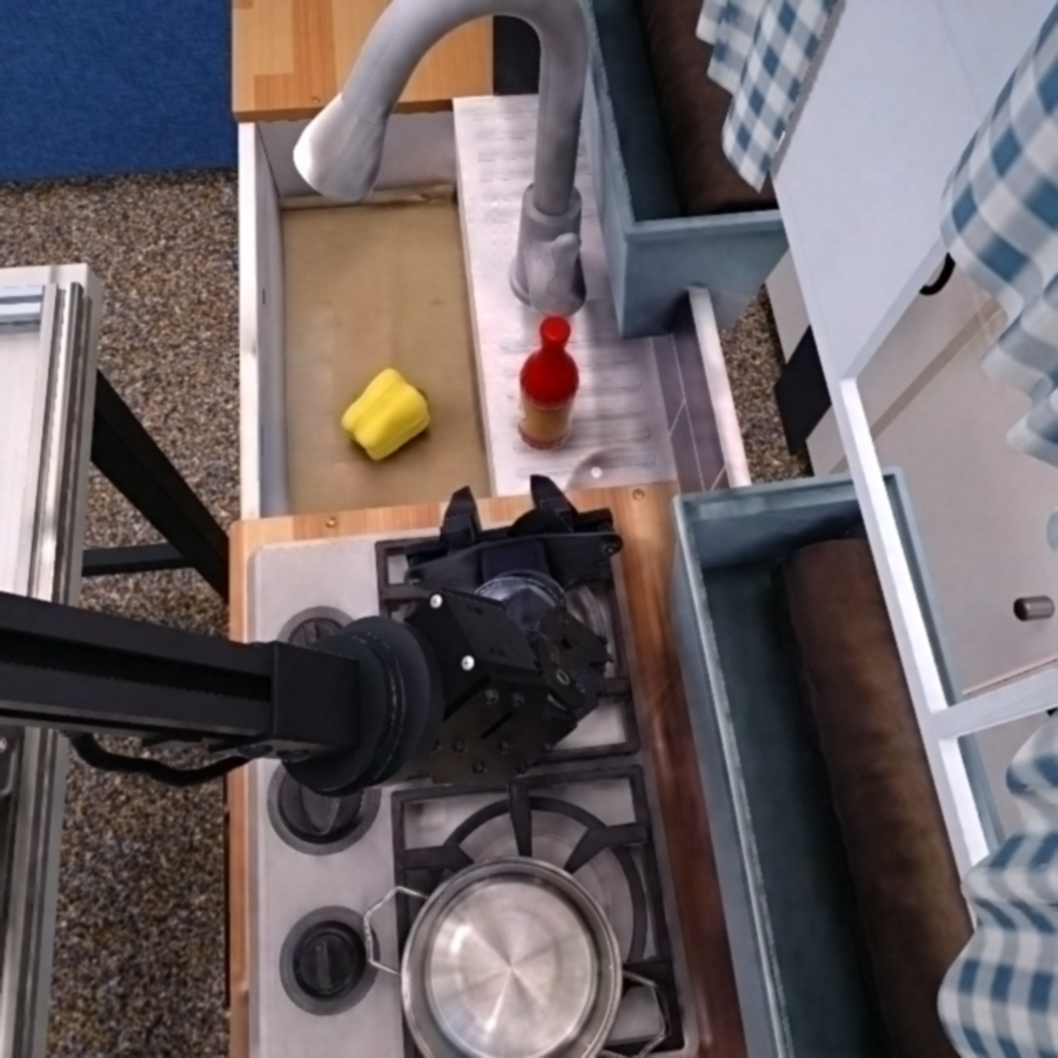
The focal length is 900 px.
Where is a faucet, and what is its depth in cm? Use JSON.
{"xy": [340, 131], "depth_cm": 42.3}
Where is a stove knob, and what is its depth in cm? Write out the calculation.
Pixel: (331, 951)
Edges: (296, 945), (360, 977)
Size in the image = sqrt((360 - 296)^2 + (977 - 945)^2) = 72 px
Physical size: about 3.5 cm
Depth = focal length * physical size / size in the image = 900 * 3.5 / 72 = 43.8 cm
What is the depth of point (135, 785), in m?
0.987
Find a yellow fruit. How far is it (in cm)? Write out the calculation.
Pixel: (393, 398)
Edges: (359, 444), (415, 388)
Size in the image = sqrt((415 - 359)^2 + (444 - 388)^2) = 79 px
Physical size: about 5.5 cm
Depth = focal length * physical size / size in the image = 900 * 5.5 / 79 = 62.7 cm
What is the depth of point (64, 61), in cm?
107.3
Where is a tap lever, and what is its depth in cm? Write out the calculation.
Pixel: (565, 298)
Edges: (527, 279), (583, 273)
Size in the image = sqrt((583 - 527)^2 + (279 - 273)^2) = 56 px
Physical size: about 3.5 cm
Depth = focal length * physical size / size in the image = 900 * 3.5 / 56 = 56.2 cm
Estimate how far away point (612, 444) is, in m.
0.569
